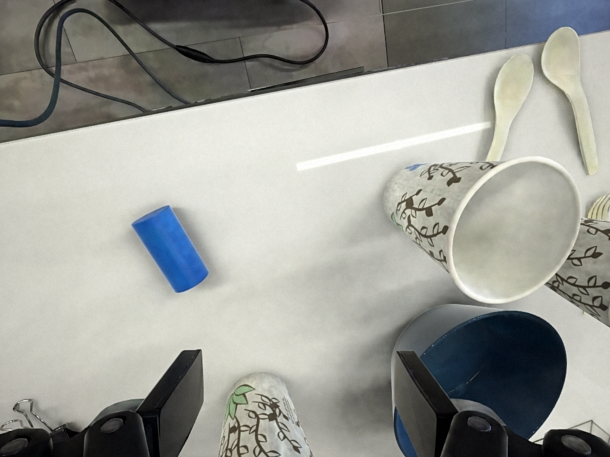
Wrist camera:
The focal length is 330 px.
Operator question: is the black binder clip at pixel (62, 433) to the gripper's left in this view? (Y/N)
Y
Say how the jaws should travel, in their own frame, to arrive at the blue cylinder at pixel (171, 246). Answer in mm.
93 millimetres left, 28 millimetres up and 107 millimetres forward
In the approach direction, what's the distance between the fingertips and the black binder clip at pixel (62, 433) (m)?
0.132 metres
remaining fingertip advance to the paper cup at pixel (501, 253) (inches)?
4.2 inches
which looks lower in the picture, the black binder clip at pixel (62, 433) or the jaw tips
the black binder clip at pixel (62, 433)
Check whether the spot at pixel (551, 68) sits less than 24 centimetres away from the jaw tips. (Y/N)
N
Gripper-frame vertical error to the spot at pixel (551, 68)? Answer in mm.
174 millimetres up
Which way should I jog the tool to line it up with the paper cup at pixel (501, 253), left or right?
right
